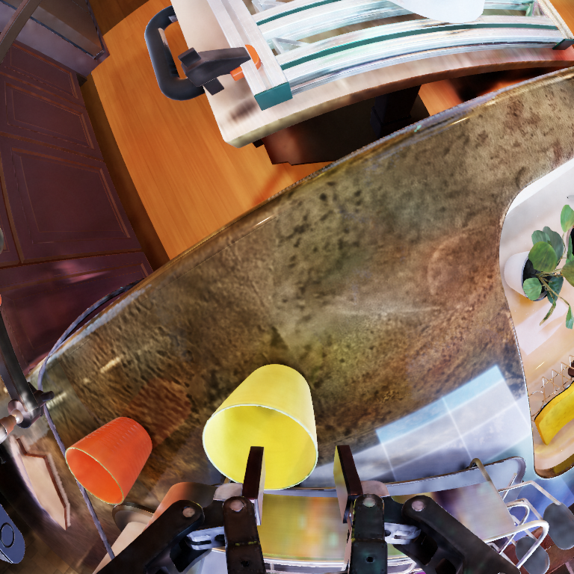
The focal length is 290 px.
Operator: Depth to the surface at (439, 18), please.
Robot: Around 19.1 cm.
Operator: Depth to the tan board seen at (51, 492), please.
Robot: Around 35.0 cm.
Operator: Depth to the yellow-green cup seen at (276, 394), please.
Robot: Around 17.7 cm.
Operator: Depth to the orange cup seen at (122, 463), please.
Robot: Around 21.4 cm.
Operator: Depth to the green plant seen at (546, 257), please.
Robot: Around 26.8 cm.
Operator: Depth to the surface at (243, 299), please.
Robot: Around 24.1 cm.
Operator: From the yellow-green cup seen at (276, 394), how far is the tan board seen at (51, 492)?
Robot: Around 60.0 cm.
Operator: Taking 54 cm as the threshold, is the surface at (530, 252) beyond it from the camera?
Robot: No.
